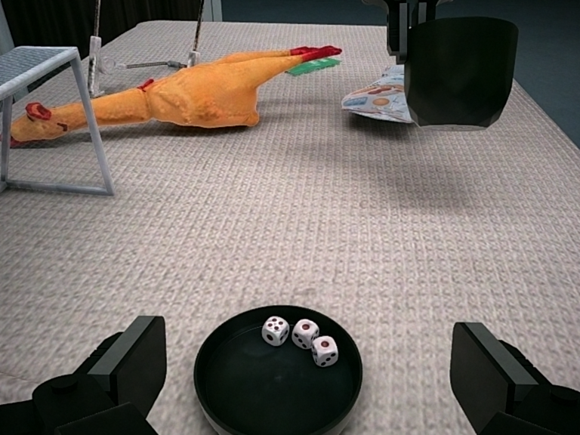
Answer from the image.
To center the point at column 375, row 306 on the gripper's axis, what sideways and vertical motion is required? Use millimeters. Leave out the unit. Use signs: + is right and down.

(44, 42)

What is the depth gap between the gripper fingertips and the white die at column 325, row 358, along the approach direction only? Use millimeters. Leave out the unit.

85

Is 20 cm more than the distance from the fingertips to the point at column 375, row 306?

yes

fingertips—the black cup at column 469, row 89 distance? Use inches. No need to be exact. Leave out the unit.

9

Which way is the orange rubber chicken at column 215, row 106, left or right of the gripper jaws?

left

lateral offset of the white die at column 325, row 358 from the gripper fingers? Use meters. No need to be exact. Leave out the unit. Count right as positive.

0.01

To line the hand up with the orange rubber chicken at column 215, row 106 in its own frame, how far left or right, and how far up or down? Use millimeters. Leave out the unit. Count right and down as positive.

(-88, -86)

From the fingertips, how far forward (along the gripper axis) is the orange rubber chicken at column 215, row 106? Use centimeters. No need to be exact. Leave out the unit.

34

